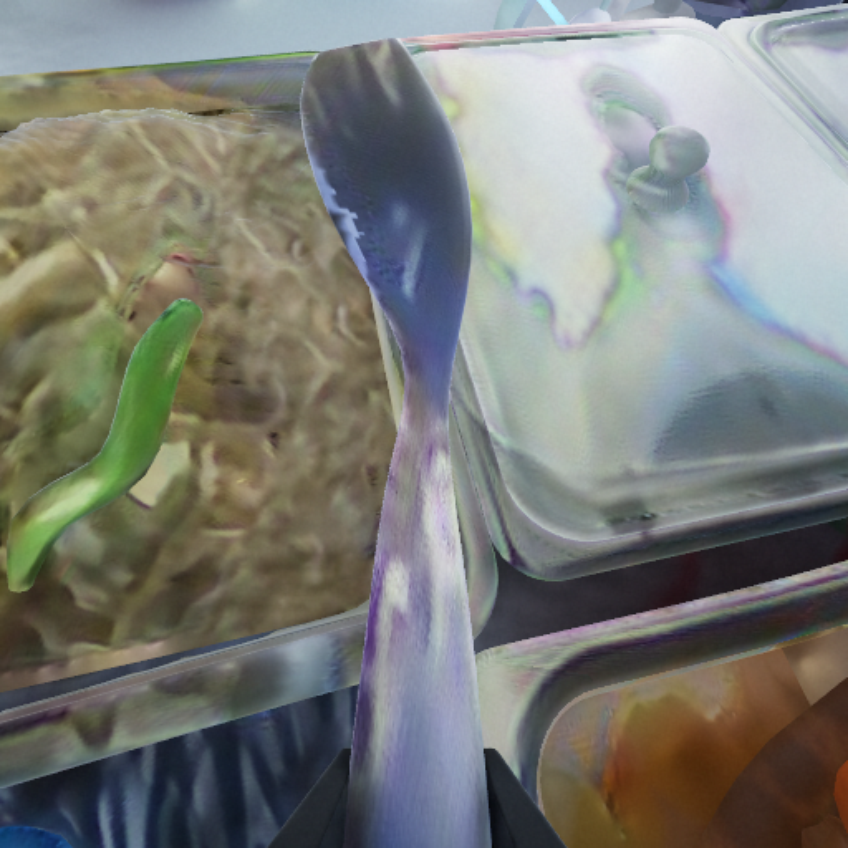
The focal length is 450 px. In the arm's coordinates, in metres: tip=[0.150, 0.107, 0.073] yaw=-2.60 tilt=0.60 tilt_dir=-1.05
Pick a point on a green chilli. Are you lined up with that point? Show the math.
Green chilli: pixel (48, 504)
Where the gripper would land if lowered straight down: (416, 717)
Gap right in the picture ≈ -0.120 m
Gap up in the picture ≈ 0.065 m
Picture right, in the arm's axes = (cos(yaw), sin(yaw)) = (cos(-2.60), sin(-2.60)) = (-0.857, -0.516)
Picture up, in the arm's axes = (-sin(yaw), cos(yaw)) = (0.516, -0.857)
Move = gap right × picture right + gap up × picture up = -0.120 × (-0.857, -0.516) + 0.065 × (0.516, -0.857) = (0.136, 0.006) m
Target = tip + move = (0.150, 0.107) + (0.136, 0.006) = (0.286, 0.113) m
Length of the move = √(0.136² + 0.006²) = 0.136 m
Lined up (within 0.02 m)? 0.136 ≥ 0.02, so no
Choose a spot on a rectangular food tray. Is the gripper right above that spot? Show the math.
Rectangular food tray: pixel (509, 529)
Where the gripper would land if lowered straight down: (416, 717)
Gap right in the picture ≈ 0.032 m
Gap up in the picture ≈ 0.063 m
Picture right, in the arm's axes = (cos(yaw), sin(yaw)) = (cos(-2.60), sin(-2.60)) = (-0.857, -0.516)
Picture up, in the arm's axes = (-sin(yaw), cos(yaw)) = (0.516, -0.857)
Move = gap right × picture right + gap up × picture up = 0.032 × (-0.857, -0.516) + 0.063 × (0.516, -0.857) = (0.005, -0.071) m
Target = tip + move = (0.150, 0.107) + (0.005, -0.071) = (0.155, 0.036) m
Length of the move = √(0.005² + (-0.071)²) = 0.071 m
Lined up (within 0.02 m)? 0.071 ≥ 0.02, so no
